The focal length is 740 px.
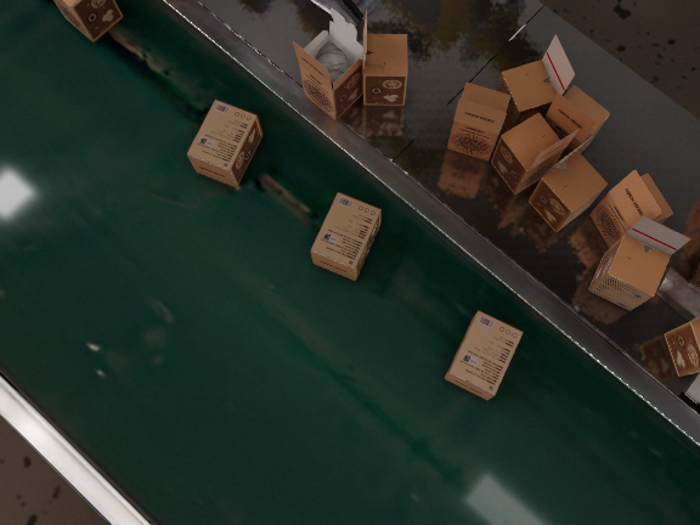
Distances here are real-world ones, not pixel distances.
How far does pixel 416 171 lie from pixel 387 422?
0.409 m

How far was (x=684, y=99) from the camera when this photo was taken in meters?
2.067

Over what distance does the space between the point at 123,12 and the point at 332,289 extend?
0.621 metres

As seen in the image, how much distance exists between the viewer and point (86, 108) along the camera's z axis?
4.145ft

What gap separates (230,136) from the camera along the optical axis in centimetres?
116.5

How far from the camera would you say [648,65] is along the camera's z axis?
6.888 feet

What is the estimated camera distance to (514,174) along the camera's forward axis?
1155 mm

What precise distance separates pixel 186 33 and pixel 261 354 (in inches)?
22.84

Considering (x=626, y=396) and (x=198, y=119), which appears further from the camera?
(x=198, y=119)

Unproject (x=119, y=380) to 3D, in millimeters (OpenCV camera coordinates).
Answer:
(-347, 179, 1135)

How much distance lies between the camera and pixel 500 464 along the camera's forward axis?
1.088 meters

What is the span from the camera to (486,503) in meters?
1.073

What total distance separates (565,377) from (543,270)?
17.2 centimetres

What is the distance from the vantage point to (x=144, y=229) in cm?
120.2

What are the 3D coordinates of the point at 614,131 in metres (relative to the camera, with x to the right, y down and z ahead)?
(0.449, -0.222, 1.232)

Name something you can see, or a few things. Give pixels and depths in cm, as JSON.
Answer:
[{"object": "closed tan box", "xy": [476, 367], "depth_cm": 105.7}]

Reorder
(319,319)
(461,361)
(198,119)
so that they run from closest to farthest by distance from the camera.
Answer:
(461,361), (319,319), (198,119)
